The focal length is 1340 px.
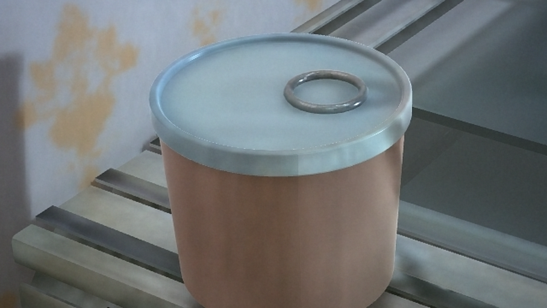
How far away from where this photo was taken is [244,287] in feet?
1.226

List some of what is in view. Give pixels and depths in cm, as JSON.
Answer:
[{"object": "cylindrical container", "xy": [261, 134], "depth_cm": 35.9}]

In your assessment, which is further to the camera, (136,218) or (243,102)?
(136,218)

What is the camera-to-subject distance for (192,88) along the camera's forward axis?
0.384 m

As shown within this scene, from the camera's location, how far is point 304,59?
0.398m

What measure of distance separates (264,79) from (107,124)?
9.9cm

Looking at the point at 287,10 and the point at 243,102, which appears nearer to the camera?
the point at 243,102

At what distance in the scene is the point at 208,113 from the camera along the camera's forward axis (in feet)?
1.216

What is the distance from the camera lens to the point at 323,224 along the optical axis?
1.185 feet

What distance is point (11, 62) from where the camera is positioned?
0.421 m

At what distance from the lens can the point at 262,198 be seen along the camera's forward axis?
0.355m

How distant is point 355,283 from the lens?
37.8 cm

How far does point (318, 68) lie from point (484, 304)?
0.086 meters

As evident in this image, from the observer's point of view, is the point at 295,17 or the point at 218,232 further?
the point at 295,17

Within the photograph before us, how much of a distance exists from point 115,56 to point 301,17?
0.384 feet

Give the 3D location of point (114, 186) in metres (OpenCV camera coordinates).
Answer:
(-0.056, 0.011, 0.467)

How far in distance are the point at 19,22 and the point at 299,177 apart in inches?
4.71

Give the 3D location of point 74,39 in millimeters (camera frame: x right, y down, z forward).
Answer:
(-66, -38, 443)
